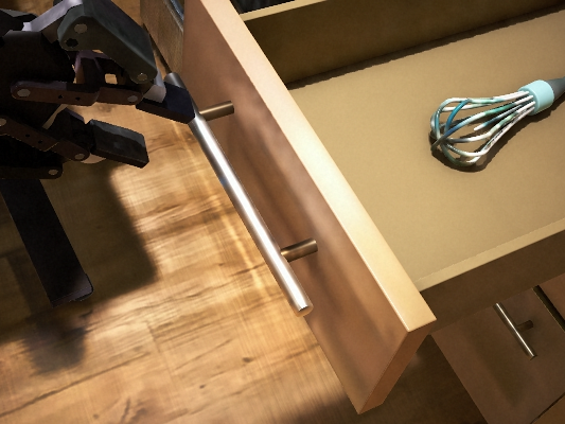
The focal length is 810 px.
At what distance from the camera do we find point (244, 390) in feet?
4.186

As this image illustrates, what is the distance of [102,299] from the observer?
4.368 ft

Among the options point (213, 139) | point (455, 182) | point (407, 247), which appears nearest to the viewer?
point (213, 139)

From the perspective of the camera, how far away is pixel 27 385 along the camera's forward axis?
1.235 metres

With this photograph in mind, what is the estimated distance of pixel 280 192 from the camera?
52.9 centimetres

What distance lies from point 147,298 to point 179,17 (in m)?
0.503

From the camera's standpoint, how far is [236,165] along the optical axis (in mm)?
590

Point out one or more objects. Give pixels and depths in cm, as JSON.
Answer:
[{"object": "whisk", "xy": [552, 89], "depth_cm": 66.6}]

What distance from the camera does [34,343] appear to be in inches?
50.13

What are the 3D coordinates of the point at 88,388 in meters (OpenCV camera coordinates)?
(-0.298, 0.271, 1.245)

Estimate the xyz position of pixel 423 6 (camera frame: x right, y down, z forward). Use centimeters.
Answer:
(11.6, -16.9, 66.3)

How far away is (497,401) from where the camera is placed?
111.5 centimetres

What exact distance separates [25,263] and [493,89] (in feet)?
3.016

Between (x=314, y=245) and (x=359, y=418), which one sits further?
(x=359, y=418)

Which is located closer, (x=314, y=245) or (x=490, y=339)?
(x=314, y=245)

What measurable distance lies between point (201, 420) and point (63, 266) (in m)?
0.319

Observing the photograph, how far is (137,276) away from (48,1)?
68.7cm

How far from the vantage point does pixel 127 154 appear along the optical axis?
1.564 feet
